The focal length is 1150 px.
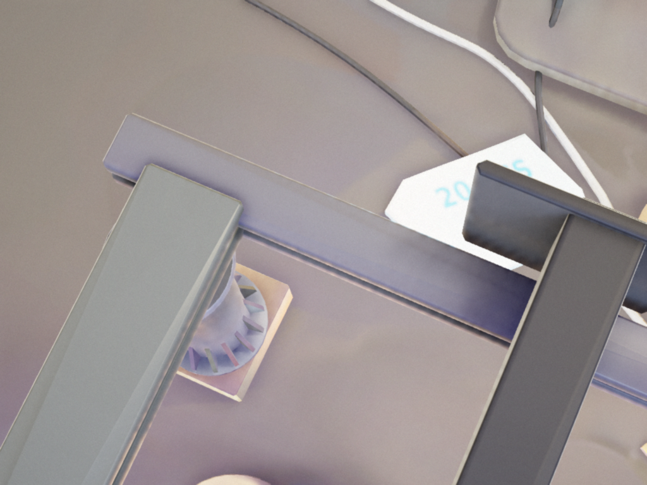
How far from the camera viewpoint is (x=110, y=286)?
1.176ft

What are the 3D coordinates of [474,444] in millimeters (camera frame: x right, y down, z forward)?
(39, 52, 297)

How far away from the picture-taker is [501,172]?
0.314 meters

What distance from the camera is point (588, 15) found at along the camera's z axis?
0.562 meters

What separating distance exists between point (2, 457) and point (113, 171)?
9.7 centimetres

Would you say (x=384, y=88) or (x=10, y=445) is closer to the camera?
(x=10, y=445)

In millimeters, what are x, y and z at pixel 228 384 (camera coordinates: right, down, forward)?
(-43, 64, 522)

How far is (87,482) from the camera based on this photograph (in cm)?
34.3

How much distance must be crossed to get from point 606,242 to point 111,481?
16.1 centimetres

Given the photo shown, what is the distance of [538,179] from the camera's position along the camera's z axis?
0.553 metres

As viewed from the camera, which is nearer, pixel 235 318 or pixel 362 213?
pixel 362 213

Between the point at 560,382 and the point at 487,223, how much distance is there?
68 mm

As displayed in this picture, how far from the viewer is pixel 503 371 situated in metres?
0.302

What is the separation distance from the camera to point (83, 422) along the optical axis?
1.141 ft

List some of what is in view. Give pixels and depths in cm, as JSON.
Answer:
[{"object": "white cable", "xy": [488, 57], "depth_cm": 57.6}]

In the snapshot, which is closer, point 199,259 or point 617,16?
point 199,259

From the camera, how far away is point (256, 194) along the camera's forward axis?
36.8cm

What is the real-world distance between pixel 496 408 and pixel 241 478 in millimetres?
244
